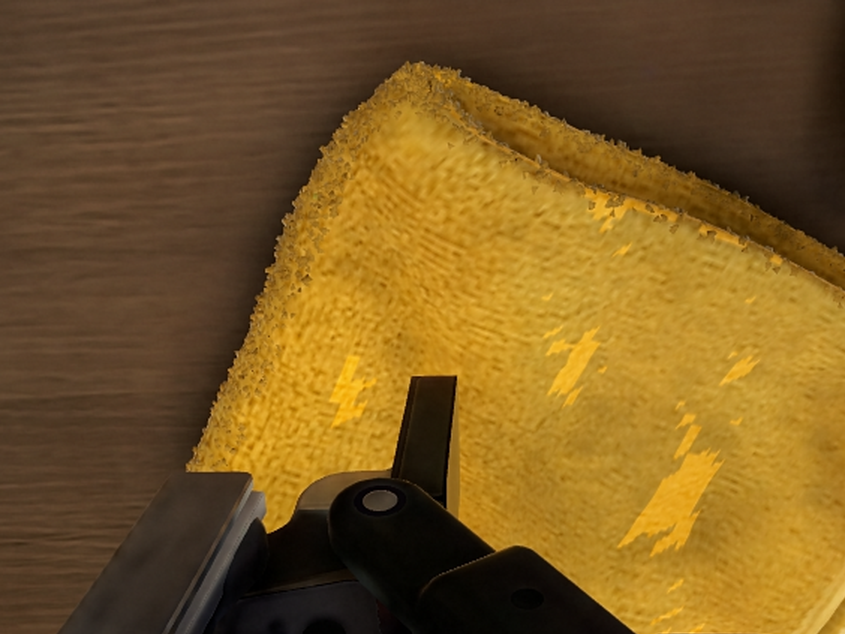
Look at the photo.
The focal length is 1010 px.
Please give the horizontal and the vertical move that line up the jaws with the spot at pixel (x=603, y=424). Use metres. Count right and down as positive.
-0.007, +0.025
Is the gripper going to be short of the spot at pixel (x=119, y=200) even after moving 0.03 m in the direction it points? (yes/no)
yes
How far are the pincers' tips from the spot at pixel (x=182, y=119)? Use metres.
0.123
what in-plane offset gets the end effector aligned with the spot at pixel (x=119, y=200) in the wrist cam view
Use metres. Use signs: + is right and down.
-0.114, -0.020
